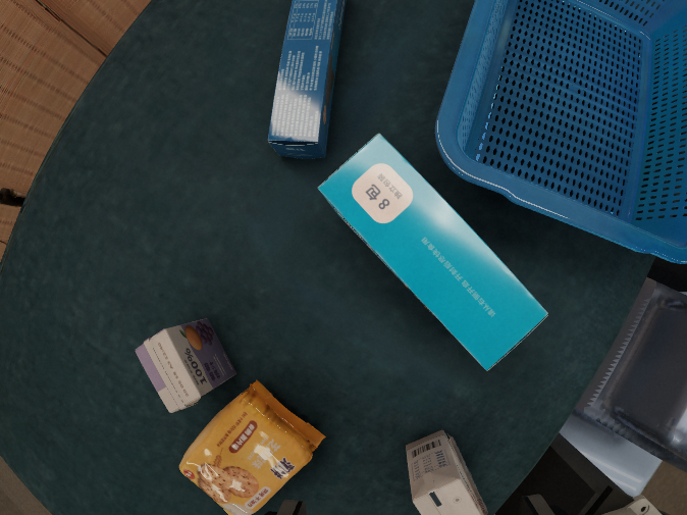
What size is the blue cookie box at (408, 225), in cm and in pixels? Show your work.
Actual size ≈ 16.0 cm
Endpoints: (346, 160), (519, 342)
Size in the image = √((519 − 346)² + (342 − 160)²) = 251 px
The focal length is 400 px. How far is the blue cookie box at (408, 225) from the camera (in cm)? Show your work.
Distance from the camera = focal length × actual size / size in the image = 400 × 16.0 / 251 = 25.5 cm
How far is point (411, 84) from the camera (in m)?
0.394
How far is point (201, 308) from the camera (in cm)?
37.4
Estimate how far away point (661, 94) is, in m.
0.366
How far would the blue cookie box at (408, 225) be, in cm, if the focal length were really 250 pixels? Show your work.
Distance from the camera = focal length × actual size / size in the image = 250 × 16.0 / 251 = 15.9 cm
